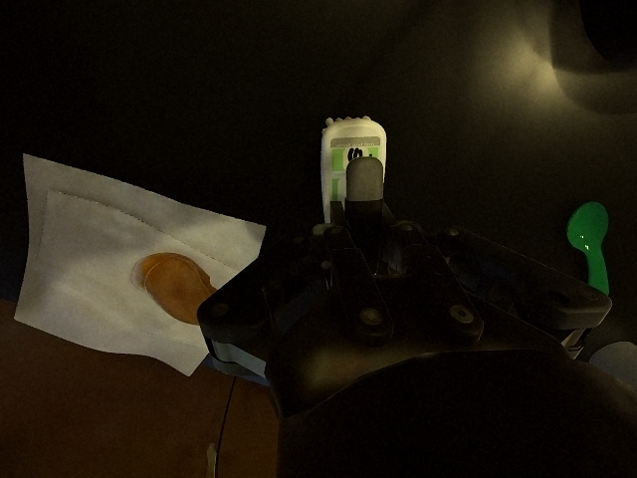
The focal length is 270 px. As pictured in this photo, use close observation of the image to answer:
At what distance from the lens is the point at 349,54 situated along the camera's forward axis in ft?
0.58

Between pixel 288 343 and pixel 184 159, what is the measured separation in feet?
0.60

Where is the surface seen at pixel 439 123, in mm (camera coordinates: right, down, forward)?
(89, -85, 203)

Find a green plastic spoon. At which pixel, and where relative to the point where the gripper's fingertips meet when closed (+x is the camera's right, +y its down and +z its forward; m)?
[591, 236], offset (0.233, 0.013, 0.085)

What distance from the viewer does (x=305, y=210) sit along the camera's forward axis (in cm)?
23.4

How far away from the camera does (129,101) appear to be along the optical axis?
0.18 metres

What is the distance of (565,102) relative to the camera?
0.656ft

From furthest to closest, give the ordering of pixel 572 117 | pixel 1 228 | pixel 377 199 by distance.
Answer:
pixel 1 228, pixel 572 117, pixel 377 199

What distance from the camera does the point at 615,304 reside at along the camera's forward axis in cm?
31.9

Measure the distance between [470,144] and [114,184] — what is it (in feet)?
0.90

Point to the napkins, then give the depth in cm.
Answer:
(84, 244), 23.6 cm

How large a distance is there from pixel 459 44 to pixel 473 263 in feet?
0.49

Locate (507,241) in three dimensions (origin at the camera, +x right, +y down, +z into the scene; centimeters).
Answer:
(18.1, 0.2, 26.3)

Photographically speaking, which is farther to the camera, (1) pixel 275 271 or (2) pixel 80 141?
(2) pixel 80 141

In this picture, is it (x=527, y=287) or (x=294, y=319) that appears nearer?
(x=527, y=287)

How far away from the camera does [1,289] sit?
261 mm

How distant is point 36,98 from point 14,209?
0.10 meters

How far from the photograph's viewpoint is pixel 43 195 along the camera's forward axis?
0.699 ft

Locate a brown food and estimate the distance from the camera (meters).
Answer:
(173, 294), 0.255 meters

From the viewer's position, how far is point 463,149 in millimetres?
214
